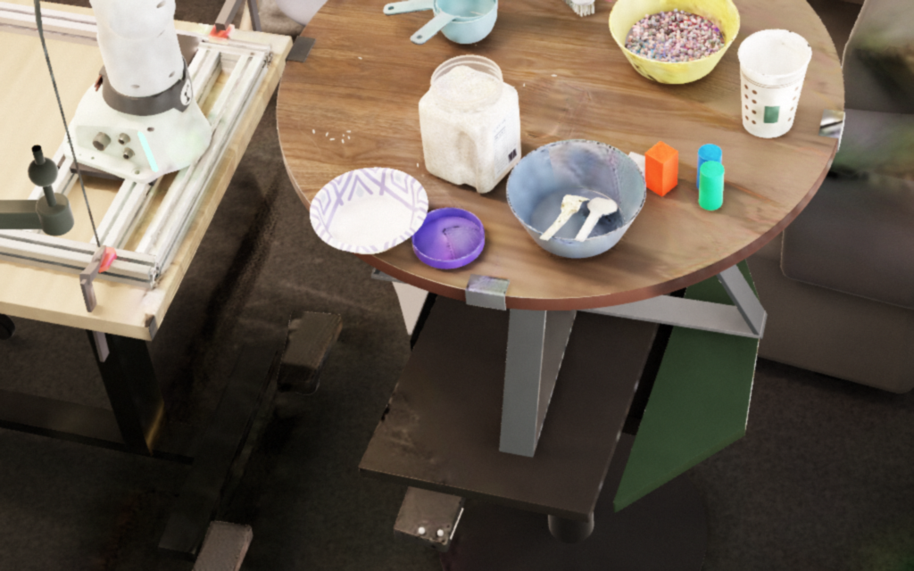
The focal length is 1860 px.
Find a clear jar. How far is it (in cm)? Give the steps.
Location: (487, 134)
Endpoints: (465, 55), (474, 187)
Size in the image = √((474 − 465)² + (187 − 55)²) = 132 px
Physical size ≈ 16.9 cm
Depth = focal length × physical size / size in the image = 1860 × 16.9 / 132 = 238.1 cm
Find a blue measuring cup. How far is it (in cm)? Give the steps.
Location: (479, 30)
Endpoints: (449, 38), (497, 15)
Size in the image = √((497 − 449)² + (38 − 15)²) = 53 px
Physical size ≈ 7.4 cm
Depth = focal length × physical size / size in the image = 1860 × 7.4 / 53 = 259.7 cm
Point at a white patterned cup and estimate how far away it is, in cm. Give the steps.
Location: (790, 57)
Endpoints: (774, 29), (774, 137)
Size in the image = 137 − 29 = 108 px
Physical size ≈ 14.0 cm
Depth = focal length × physical size / size in the image = 1860 × 14.0 / 108 = 241.1 cm
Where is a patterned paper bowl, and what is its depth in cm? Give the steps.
Location: (358, 202)
Endpoints: (309, 211), (427, 211)
Size in the image = 427 − 309 = 118 px
Physical size ≈ 14.9 cm
Depth = focal length × physical size / size in the image = 1860 × 14.9 / 118 = 234.9 cm
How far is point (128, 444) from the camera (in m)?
3.365
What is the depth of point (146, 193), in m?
2.758
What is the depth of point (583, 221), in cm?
234.5
